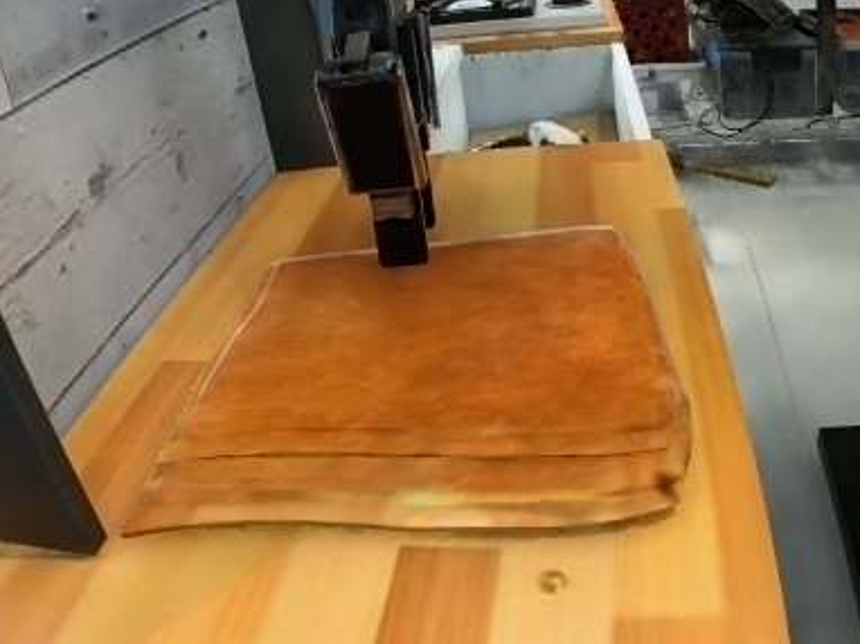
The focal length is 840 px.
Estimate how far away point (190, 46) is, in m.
0.437
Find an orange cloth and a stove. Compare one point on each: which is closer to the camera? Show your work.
Orange cloth: pixel (413, 386), depth ≈ 28.8 cm
Stove: pixel (539, 7), depth ≈ 83.5 cm
Compare the depths: 28.8 < 83.5
Closer to the camera: orange cloth
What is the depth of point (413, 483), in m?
0.248
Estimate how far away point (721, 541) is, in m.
0.204
